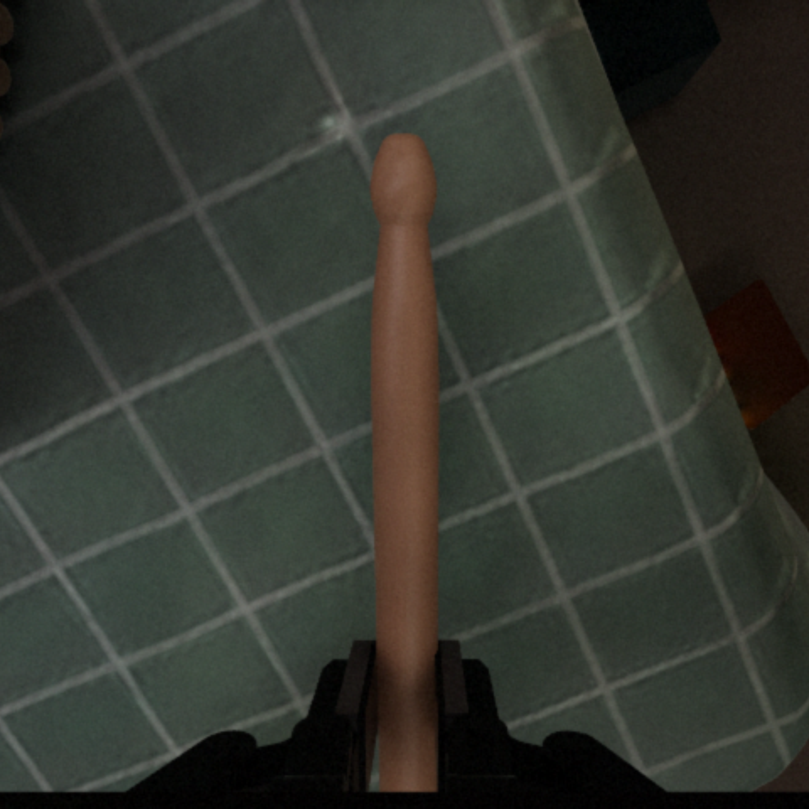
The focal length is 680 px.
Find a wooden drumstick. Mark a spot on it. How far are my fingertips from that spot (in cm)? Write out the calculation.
Where the fingertips would meet: at (406, 687), depth ≈ 17.7 cm
Wooden drumstick: at (413, 331), depth ≈ 14.7 cm
Forward = object depth - fingertip depth = 14.7 - 17.7 = -3.0 cm
Right of the fingertips ≈ 0.3 cm
Down from the fingertips ≈ -8.9 cm
Distance = √(forward² + right² + down²) = √((-3.0)² + 0.3² + (-8.9)²) = 9.4 cm
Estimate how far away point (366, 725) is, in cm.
14.9
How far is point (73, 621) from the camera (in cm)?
22.5
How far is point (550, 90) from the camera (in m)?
0.19
